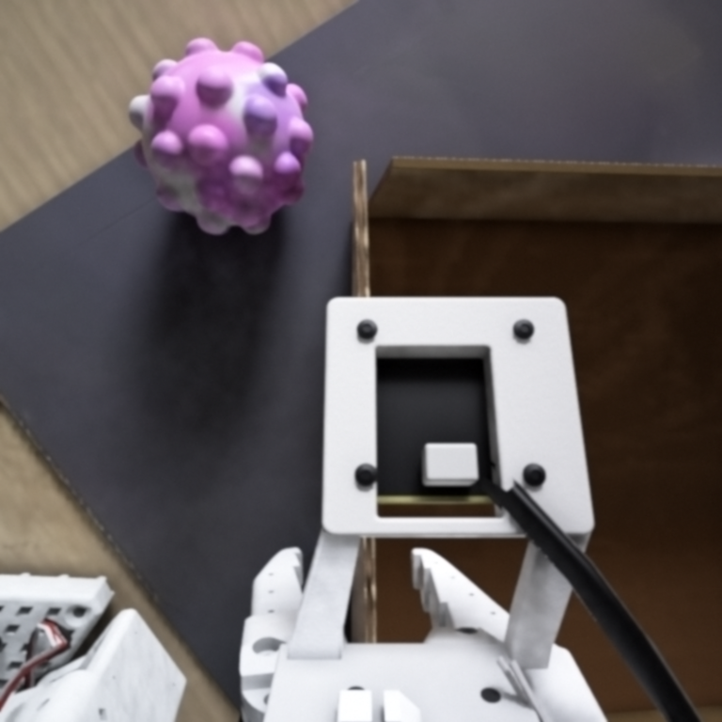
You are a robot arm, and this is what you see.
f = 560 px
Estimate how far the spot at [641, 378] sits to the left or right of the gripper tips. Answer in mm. The TCP must translate sideways to align with the spot at [641, 378], by 128 mm to the right.
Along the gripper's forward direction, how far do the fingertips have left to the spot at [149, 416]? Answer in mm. Measured along the approach axis, the fingertips are short of the spot at [149, 416] by 61 mm.
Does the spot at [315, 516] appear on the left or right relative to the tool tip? The lateral correction needed for the spot at [315, 516] is to the left.
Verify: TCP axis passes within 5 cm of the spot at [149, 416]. no
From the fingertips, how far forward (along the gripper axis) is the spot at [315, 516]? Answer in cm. The forward distance from the fingertips along the tool axis to the spot at [315, 516] is 6.5 cm.
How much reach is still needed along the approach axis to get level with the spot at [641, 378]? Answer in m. Along the tool axis, the spot at [641, 378] sits beyond the tool tip by 0.078 m.
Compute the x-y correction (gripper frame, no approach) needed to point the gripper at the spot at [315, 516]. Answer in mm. Aligning the claw with the spot at [315, 516] in the end effector's frame takes 21 mm to the left and 16 mm down.
